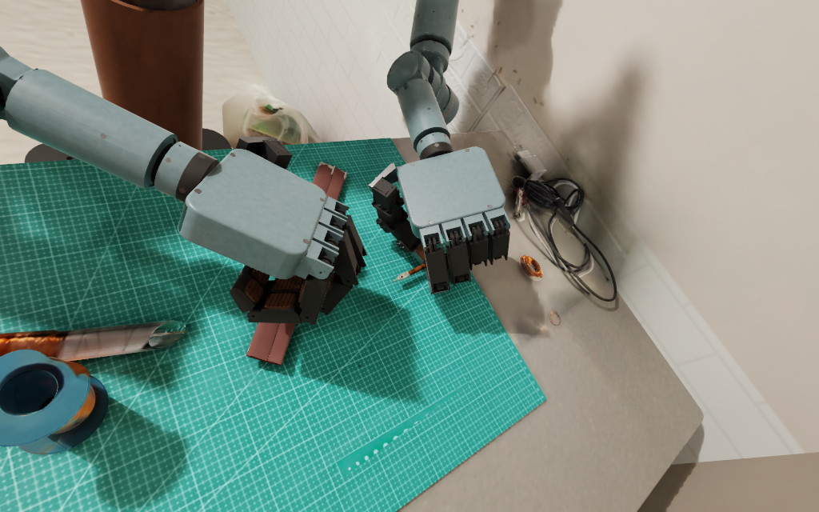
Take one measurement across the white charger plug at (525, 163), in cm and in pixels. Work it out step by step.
Physical size: about 6.5 cm
Endpoints: (515, 153), (539, 177)
Apparent size = sqrt((539 - 515)^2 + (177 - 153)^2) = 34 px
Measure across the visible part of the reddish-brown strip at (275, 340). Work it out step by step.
Physical size: about 3.4 cm
Endpoints: (254, 334), (288, 345)
Apparent size = sqrt((288 - 254)^2 + (345 - 334)^2) = 36 px
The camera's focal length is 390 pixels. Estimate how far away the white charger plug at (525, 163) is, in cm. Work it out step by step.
Depth = focal length * physical size / apparent size = 390 * 6.5 / 34 = 74.6 cm
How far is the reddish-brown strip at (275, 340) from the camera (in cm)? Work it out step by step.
Depth = focal length * physical size / apparent size = 390 * 3.4 / 36 = 36.8 cm
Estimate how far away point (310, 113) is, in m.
1.52
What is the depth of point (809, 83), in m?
0.48
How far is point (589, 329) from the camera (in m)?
0.62
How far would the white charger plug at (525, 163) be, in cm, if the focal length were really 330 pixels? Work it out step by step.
Depth = focal length * physical size / apparent size = 330 * 6.5 / 34 = 63.1 cm
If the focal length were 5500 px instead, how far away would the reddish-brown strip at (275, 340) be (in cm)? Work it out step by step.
Depth = focal length * physical size / apparent size = 5500 * 3.4 / 36 = 519.4 cm
